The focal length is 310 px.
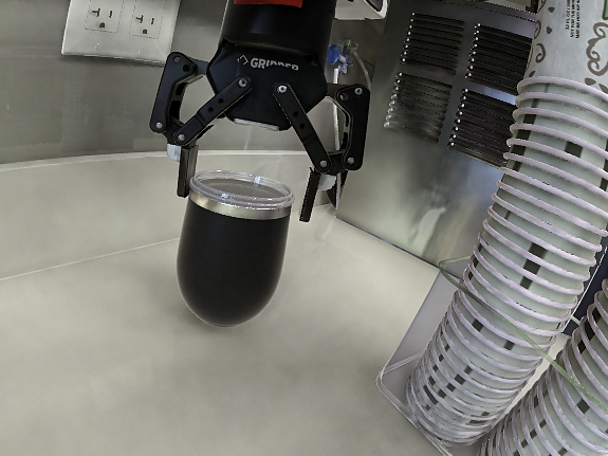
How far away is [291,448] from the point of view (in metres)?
0.163

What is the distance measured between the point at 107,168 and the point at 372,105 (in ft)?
1.387

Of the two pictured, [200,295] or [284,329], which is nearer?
[200,295]

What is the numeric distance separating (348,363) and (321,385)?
3.8 centimetres

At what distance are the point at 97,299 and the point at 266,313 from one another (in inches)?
6.20

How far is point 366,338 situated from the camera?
0.933 feet

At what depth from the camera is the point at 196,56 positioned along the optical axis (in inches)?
11.62

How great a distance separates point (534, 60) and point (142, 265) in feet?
1.233

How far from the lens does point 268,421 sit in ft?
0.583

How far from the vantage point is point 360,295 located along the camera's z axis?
13.89 inches

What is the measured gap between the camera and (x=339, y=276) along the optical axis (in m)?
0.383

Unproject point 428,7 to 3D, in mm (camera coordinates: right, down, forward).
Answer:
(218, -359, 398)

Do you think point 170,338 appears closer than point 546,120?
No

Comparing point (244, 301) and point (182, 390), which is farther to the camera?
point (244, 301)

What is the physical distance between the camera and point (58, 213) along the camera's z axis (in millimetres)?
226

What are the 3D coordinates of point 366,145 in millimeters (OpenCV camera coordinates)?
(110, -142, 519)

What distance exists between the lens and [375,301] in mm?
350
